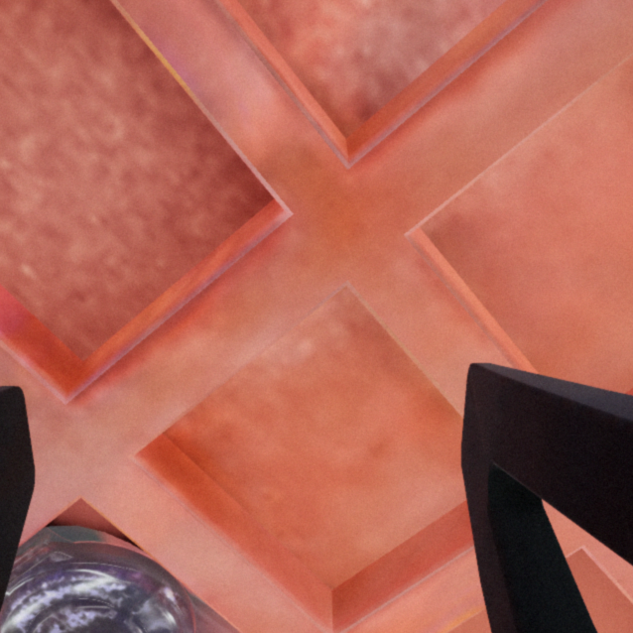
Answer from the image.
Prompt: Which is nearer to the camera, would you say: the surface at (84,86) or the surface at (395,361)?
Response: Looks like the surface at (84,86).

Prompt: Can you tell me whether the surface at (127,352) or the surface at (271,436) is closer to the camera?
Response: That would be the surface at (127,352).

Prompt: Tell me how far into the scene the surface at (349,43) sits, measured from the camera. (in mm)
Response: Its depth is about 149 mm.

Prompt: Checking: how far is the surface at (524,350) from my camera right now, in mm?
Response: Estimated at 176 mm.

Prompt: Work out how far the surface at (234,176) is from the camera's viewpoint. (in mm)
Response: 159 mm or so.

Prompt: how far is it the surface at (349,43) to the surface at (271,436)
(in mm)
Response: I'd say 84 mm.

